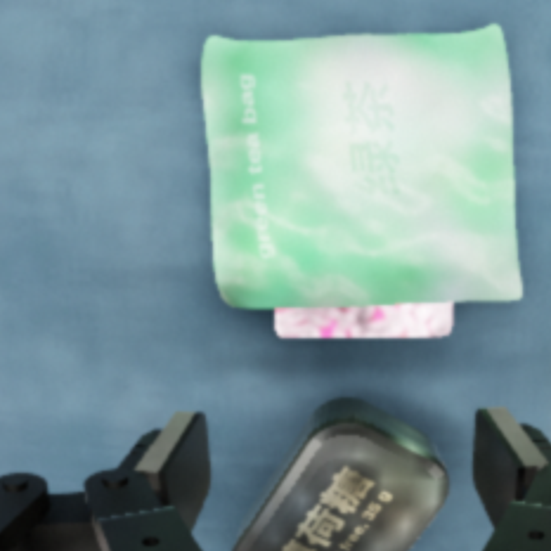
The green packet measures 3.7 inches across.
